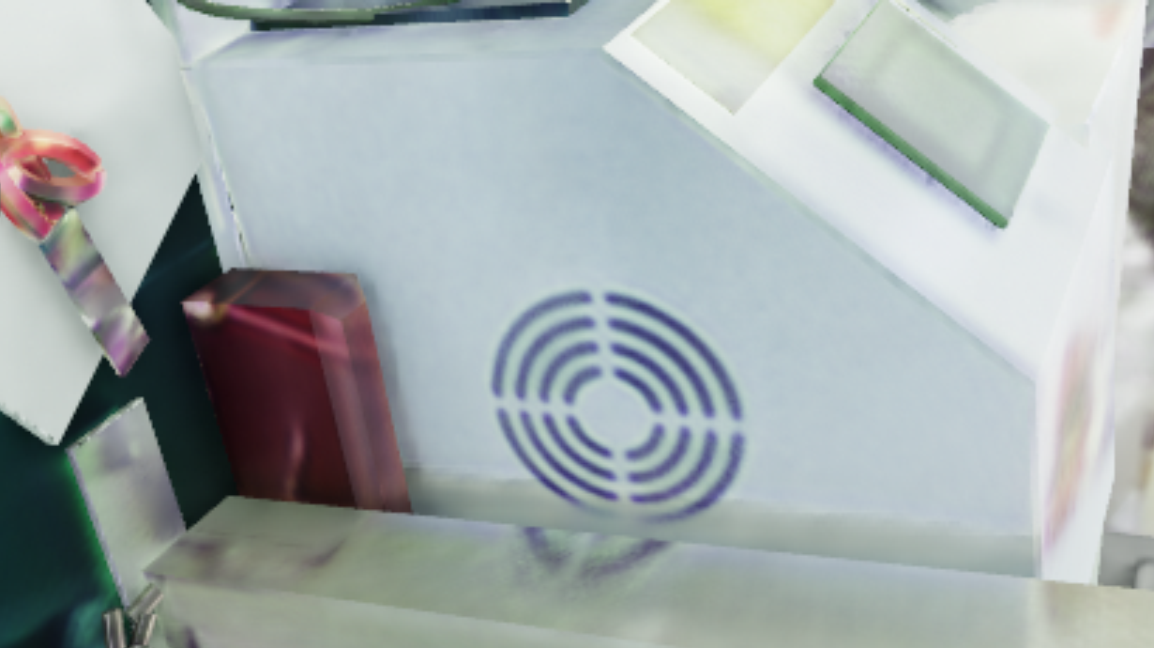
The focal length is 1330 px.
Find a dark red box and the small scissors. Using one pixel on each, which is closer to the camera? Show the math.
Dark red box: pixel (311, 429), depth ≈ 47.1 cm
Small scissors: pixel (85, 277), depth ≈ 41.7 cm
Compare the depths: 41.7 < 47.1
Closer: small scissors
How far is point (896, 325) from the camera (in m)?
0.384
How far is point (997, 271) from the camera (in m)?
0.404
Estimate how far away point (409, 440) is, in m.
0.505
